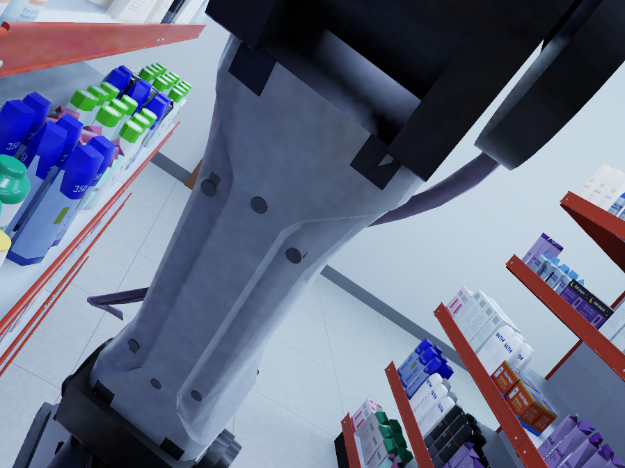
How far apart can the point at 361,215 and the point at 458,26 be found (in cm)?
5.7

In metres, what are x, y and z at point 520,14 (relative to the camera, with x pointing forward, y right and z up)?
(0.117, 0.039, 0.041)

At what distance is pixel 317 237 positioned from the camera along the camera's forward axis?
0.574 feet

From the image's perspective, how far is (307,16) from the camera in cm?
16.5

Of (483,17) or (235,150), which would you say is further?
(235,150)

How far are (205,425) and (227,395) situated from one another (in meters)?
0.017

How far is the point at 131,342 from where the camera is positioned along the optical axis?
0.810 feet

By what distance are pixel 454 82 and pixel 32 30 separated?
1.632ft

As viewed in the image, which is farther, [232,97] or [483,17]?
[232,97]

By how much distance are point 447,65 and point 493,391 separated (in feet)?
6.381

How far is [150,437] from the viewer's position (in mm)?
277

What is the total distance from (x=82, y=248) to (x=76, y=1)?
96.2 centimetres

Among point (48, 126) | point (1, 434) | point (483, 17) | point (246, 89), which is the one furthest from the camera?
point (1, 434)

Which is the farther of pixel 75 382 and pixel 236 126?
pixel 75 382

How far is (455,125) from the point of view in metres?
0.134

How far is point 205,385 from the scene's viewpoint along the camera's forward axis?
0.786 feet

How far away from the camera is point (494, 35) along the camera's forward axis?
12.1cm

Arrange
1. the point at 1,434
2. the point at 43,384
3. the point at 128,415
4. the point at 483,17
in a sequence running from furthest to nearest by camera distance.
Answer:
1. the point at 43,384
2. the point at 1,434
3. the point at 128,415
4. the point at 483,17

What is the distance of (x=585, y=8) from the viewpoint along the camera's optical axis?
137 mm

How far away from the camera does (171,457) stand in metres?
0.277

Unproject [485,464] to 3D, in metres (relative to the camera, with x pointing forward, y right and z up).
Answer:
(1.894, 0.524, -0.697)

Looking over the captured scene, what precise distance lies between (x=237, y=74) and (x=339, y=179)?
0.121ft

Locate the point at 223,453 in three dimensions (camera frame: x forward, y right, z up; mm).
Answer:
(308, -44, -108)
